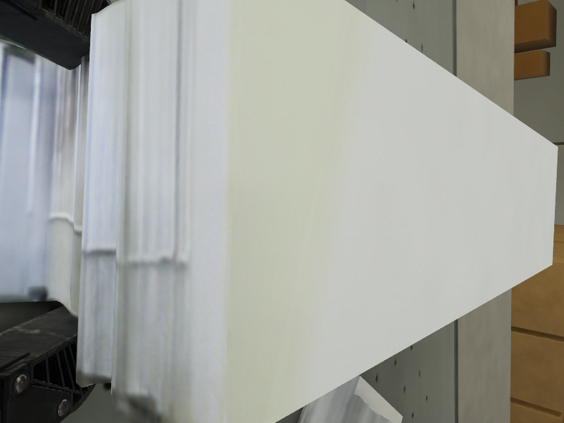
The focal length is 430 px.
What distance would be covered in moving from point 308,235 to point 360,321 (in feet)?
0.122

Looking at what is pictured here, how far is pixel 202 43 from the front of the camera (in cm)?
8.5

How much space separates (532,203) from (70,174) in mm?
291

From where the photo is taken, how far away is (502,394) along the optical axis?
2.698 feet

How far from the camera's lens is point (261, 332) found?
9.1 cm

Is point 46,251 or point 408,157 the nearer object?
point 408,157

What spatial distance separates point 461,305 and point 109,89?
0.168 meters

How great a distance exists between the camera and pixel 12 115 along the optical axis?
0.159 m

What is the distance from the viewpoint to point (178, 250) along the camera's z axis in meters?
0.090

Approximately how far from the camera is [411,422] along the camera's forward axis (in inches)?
19.23

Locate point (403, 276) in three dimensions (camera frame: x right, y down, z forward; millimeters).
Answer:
(40, 21, 145)

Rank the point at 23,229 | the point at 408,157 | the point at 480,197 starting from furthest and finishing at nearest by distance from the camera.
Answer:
the point at 480,197
the point at 23,229
the point at 408,157

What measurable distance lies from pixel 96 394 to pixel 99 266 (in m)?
0.115

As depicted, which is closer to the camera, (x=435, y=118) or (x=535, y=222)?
(x=435, y=118)

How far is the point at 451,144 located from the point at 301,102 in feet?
0.327

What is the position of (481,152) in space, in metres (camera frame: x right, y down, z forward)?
(0.095, -0.028, 0.207)

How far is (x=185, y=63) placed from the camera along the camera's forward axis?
8.9cm

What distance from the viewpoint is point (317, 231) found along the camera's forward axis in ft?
0.345

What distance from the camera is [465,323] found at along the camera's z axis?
62.9 cm

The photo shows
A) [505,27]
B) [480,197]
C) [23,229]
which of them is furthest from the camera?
[505,27]

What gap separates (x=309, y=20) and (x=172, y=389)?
0.288 feet

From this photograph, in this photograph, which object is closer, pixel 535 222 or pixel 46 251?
pixel 46 251

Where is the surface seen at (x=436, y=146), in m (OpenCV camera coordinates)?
(0.058, -0.025, 0.163)
